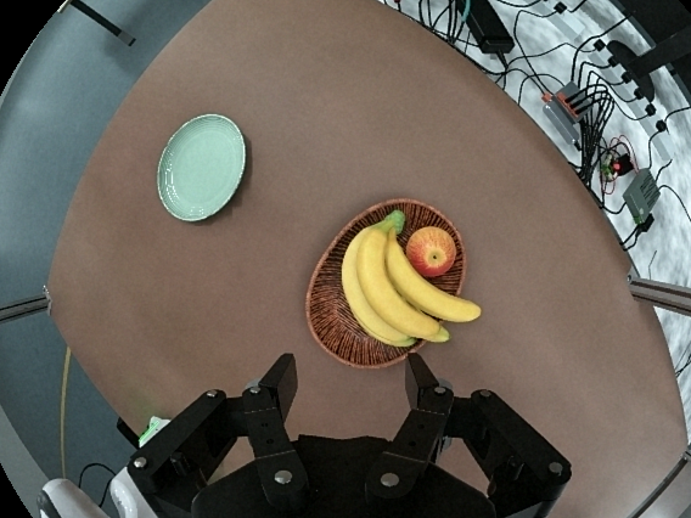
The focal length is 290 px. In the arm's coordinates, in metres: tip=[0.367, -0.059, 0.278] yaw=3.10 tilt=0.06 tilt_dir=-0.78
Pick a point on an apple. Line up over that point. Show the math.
Apple: at (436, 247)
Spot straight below the gripper: (363, 295)
Offset right in the picture ~ 0.098 m
Offset up in the picture ~ 0.064 m
Picture right, in the arm's axes = (cos(yaw), sin(yaw)) = (cos(3.10), sin(3.10)) = (-0.999, 0.042)
Picture up, in the arm's axes = (-sin(yaw), cos(yaw)) = (-0.042, -0.999)
Move = offset right * picture right + offset up * picture up = 0.098 * (-0.999, 0.042) + 0.064 * (-0.042, -0.999) = (-0.101, -0.060) m
New position = tip + move = (0.367, -0.059) + (-0.101, -0.060) = (0.266, -0.119) m
Distance to move = sqrt((-0.101)**2 + (-0.060)**2) = 0.117 m
Lined up before moving (within 0.02 m)? 0.117 >= 0.02, so no
